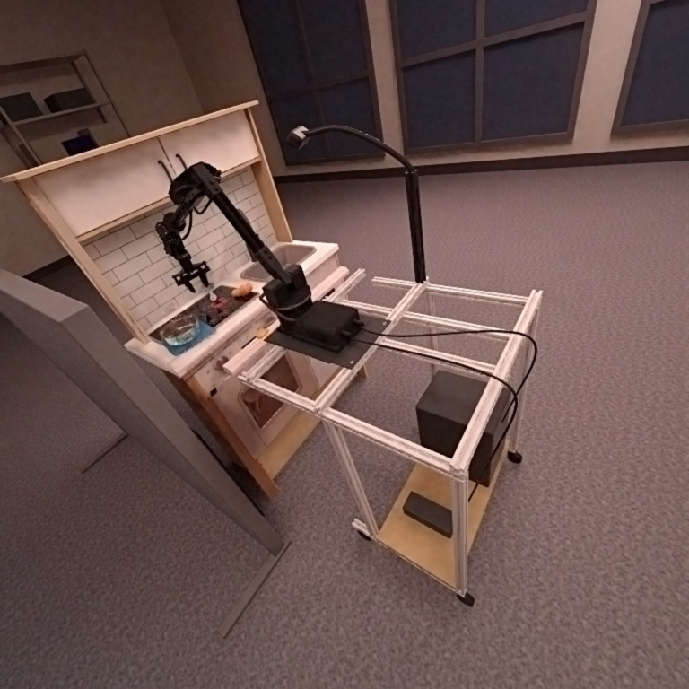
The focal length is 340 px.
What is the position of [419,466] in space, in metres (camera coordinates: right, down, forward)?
(0.236, 0.383, 1.073)

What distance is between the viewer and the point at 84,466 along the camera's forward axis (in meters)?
1.48

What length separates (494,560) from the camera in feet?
3.00

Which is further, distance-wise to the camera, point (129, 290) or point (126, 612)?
point (126, 612)

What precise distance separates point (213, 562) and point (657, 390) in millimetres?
1593

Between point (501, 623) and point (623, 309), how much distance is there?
139.2 cm

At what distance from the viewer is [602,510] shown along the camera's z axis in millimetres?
948

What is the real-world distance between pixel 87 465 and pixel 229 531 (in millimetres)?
823

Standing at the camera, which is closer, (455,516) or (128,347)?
(455,516)

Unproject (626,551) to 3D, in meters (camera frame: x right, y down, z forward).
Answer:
(0.719, 0.527, 0.868)

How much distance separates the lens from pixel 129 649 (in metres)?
0.94

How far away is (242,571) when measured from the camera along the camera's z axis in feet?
3.39

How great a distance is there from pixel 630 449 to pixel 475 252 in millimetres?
1460

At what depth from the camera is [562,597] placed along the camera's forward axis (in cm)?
82.8

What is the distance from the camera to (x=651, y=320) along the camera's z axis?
4.703ft

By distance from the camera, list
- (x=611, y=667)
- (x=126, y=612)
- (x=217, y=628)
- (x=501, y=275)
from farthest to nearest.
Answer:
(x=501, y=275)
(x=126, y=612)
(x=217, y=628)
(x=611, y=667)

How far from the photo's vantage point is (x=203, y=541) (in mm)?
1132
